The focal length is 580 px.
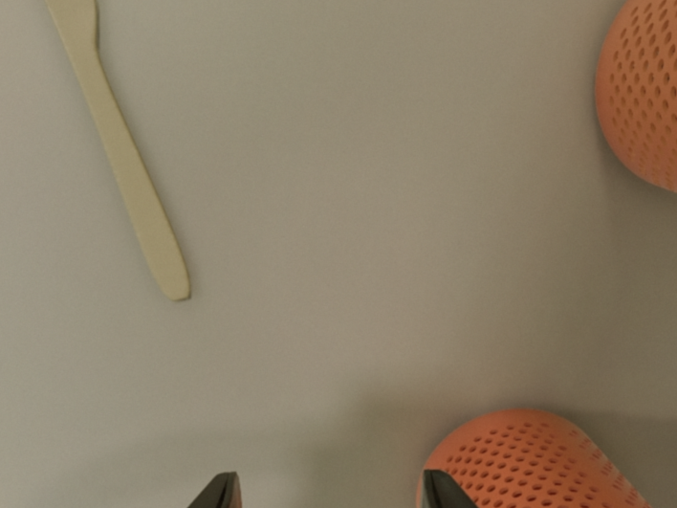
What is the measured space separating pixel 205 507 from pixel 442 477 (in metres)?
0.035

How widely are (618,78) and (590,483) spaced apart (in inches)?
5.32

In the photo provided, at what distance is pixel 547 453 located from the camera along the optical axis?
8.29 inches

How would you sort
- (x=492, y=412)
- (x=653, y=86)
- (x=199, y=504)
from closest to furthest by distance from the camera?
(x=199, y=504) < (x=653, y=86) < (x=492, y=412)

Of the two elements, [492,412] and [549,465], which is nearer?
[549,465]

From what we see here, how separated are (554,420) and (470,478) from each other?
4.8 cm

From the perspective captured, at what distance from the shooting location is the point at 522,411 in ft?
0.786

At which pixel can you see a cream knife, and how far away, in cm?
(80,47), 19.2 cm

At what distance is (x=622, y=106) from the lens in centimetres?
19.0

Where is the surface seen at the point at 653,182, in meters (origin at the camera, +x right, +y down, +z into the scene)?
(0.113, -0.026, 0.208)

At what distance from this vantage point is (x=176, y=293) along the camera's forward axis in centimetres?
21.8

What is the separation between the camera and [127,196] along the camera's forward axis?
207 mm

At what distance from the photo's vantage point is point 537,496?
0.625ft

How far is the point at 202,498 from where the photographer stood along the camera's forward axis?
0.270 ft

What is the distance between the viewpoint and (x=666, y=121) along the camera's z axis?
0.548ft

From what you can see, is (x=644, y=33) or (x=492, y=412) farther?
(x=492, y=412)

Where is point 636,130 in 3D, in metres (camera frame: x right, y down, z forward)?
(0.096, -0.040, 0.186)

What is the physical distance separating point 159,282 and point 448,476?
154 mm
